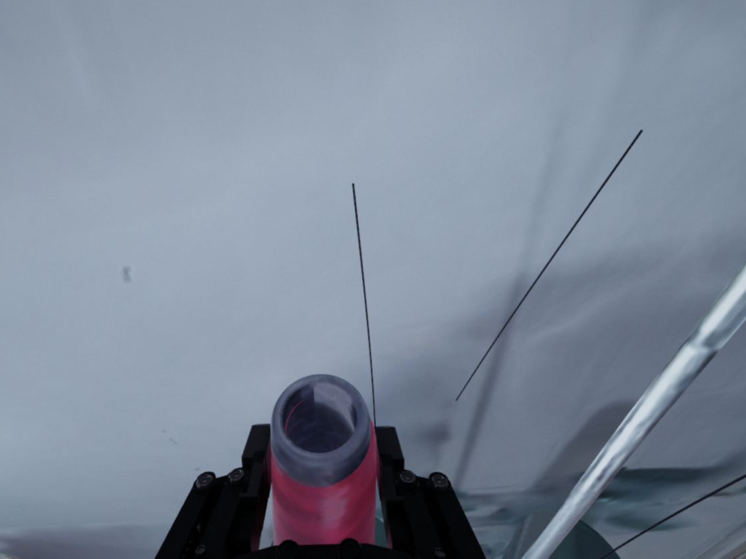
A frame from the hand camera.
[request] how much sideways and how much vertical for the gripper to target the green thread stand at (530,533)
[A] 13.3 centimeters left, then 12.9 centimeters up
[B] 13.3 centimeters right, then 12.9 centimeters up
[C] 13.3 centimeters left, then 12.9 centimeters down
[D] 13.3 centimeters right, then 12.9 centimeters down
[reply] [D]
[request] How much further along its pointing direction must the tool tip go to reach the level of the green thread stand at (530,533)?
[A] 20.9 centimeters
[B] 12.6 centimeters
[C] 4.6 centimeters
[D] 7.7 centimeters
[reply] [D]
